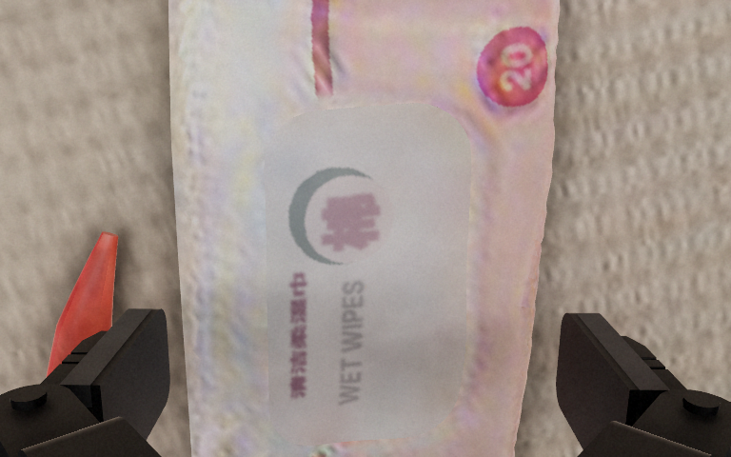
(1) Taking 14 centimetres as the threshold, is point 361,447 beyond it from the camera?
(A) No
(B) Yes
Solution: B
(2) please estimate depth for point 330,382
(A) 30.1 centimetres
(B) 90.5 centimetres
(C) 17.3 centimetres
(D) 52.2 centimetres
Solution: C
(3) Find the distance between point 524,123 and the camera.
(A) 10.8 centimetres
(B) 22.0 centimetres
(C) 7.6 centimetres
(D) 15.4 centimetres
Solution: D
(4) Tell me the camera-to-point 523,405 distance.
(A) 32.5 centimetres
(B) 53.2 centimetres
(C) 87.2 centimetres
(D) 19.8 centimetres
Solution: D
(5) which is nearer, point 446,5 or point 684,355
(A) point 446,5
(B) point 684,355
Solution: A
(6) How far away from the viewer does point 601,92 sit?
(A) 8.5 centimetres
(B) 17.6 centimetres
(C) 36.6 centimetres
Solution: B
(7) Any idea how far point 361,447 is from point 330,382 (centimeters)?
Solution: 2.4 centimetres.
